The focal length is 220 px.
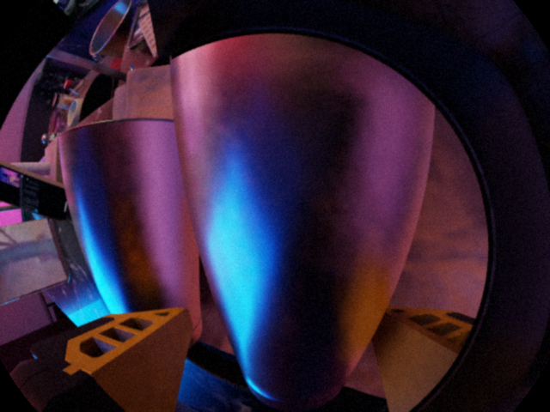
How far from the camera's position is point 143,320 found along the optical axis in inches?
2.56

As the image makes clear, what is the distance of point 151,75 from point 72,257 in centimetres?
33.7

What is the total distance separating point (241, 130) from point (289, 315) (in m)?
0.041

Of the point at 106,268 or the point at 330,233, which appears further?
the point at 106,268

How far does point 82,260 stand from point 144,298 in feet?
0.921

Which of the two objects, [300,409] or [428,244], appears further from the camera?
[428,244]

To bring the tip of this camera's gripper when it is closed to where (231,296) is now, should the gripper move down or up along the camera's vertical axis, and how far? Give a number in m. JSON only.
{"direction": "up", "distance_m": 0.029}

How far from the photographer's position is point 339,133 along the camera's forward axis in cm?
3.2

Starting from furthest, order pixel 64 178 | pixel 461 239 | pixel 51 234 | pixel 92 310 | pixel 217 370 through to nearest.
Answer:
pixel 51 234 > pixel 92 310 > pixel 217 370 > pixel 461 239 > pixel 64 178

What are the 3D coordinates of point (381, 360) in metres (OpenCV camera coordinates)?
(0.047, 0.068, 0.070)

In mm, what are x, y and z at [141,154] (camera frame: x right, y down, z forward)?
(-52, -20, 71)

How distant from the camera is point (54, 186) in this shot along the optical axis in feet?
0.642

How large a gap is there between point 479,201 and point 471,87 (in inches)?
4.63

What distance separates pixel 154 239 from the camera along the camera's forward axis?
3.30 inches

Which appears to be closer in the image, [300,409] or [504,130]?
[504,130]

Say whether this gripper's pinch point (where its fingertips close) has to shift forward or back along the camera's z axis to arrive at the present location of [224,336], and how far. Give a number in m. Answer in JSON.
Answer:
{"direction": "forward", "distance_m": 0.060}

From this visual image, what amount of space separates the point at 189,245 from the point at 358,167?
95 mm

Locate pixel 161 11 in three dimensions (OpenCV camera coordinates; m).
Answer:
(-0.009, -0.015, 0.010)

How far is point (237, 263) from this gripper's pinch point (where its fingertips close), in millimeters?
59

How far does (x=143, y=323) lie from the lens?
0.065 metres

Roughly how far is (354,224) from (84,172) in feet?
0.311

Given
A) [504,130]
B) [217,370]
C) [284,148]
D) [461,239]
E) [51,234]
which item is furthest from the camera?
[51,234]

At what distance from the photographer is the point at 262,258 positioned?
0.042 metres

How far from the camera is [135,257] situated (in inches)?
3.13

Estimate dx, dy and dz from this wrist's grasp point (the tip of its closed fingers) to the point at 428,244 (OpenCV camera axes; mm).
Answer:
(83, -31, 11)

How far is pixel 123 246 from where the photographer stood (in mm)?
76

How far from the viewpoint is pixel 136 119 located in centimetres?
6.6
